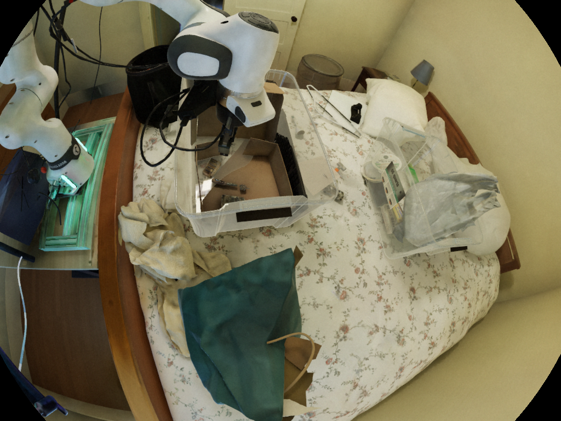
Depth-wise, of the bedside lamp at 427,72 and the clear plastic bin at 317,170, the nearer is the clear plastic bin.
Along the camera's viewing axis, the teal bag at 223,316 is 365 mm out.
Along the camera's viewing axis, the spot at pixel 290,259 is 439 mm out.
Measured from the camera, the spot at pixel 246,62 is 277 mm away.
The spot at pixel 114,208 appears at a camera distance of 477 mm.
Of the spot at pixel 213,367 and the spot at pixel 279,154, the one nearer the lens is the spot at pixel 213,367.
